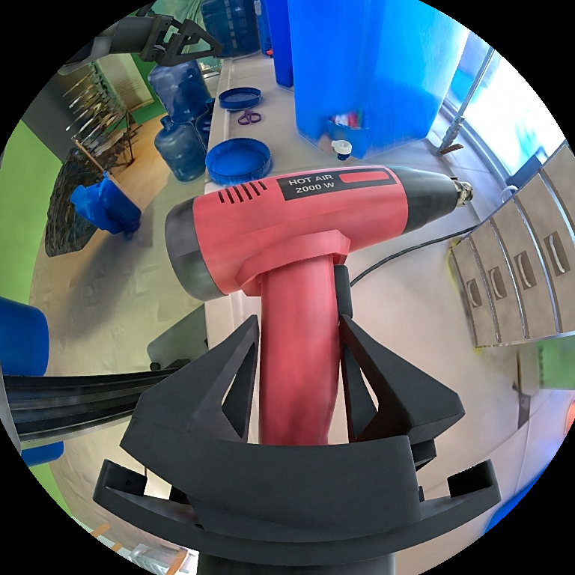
1. How far off is the water bottle at (184, 81) from whoever took this picture? Report lengths in cm. Roughly is fine.
61 centimetres
2. The black heat gun cord at (400, 253) or the red heat gun at (298, 287): which one is farther away from the camera?
the black heat gun cord
3. Does the blue lid at (236, 168) sit beyond the 50 centimetres mark from the camera? Answer yes or no.
no
4. Say whether the point at (195, 335) sits closer to the lens than the point at (435, 415) does. Answer yes or no.
no
5. How much distance separates the camera from the point at (354, 209)? Report lengths in cm. Roughly is fine.
12 centimetres
